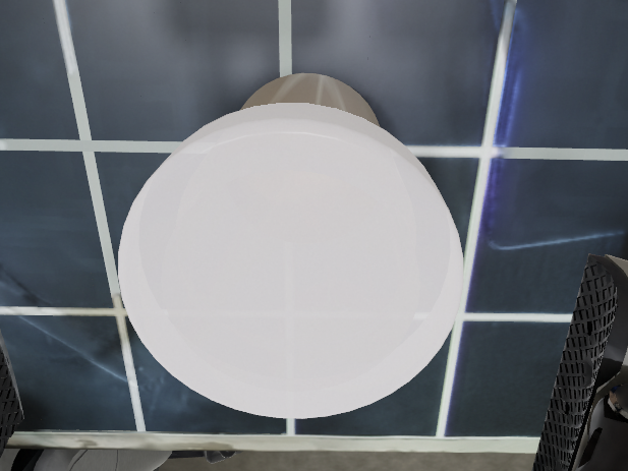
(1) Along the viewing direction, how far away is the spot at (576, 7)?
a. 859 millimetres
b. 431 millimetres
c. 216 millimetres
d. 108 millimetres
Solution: c
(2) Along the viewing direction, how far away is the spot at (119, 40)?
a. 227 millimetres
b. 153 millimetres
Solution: a
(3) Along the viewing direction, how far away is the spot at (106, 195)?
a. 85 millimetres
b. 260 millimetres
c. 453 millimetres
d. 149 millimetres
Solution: b
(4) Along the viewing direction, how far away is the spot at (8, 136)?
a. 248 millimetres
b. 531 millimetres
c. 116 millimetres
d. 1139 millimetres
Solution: a
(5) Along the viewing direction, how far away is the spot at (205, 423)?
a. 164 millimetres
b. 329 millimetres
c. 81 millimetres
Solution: b
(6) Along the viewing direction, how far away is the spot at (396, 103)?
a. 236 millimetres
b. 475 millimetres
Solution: a
